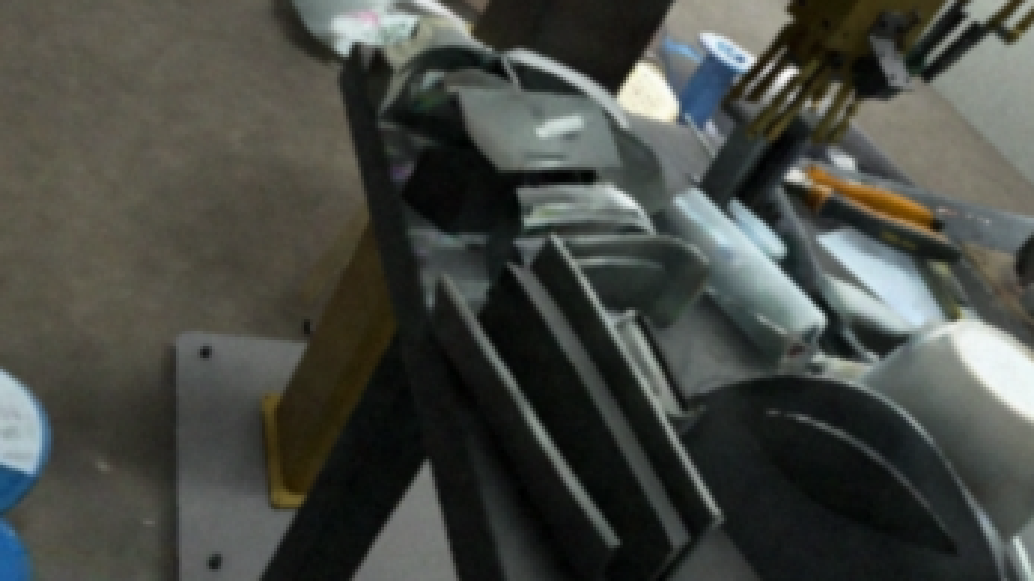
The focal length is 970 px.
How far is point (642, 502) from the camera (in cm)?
36.5
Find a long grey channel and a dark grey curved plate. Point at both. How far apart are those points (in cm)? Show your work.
Long grey channel: pixel (609, 472), depth: about 38.1 cm
Dark grey curved plate: pixel (847, 472), depth: about 40.1 cm
Gap in the image plane: about 10.0 cm
Depth gap = 40.1 - 38.1 = 2.0 cm
Straight-line distance = sqrt(gap in the image plane^2 + depth gap^2) = sqrt(10.0^2 + 2.0^2) = 10.2 cm
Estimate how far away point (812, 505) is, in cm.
41.1
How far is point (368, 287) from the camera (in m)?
1.24
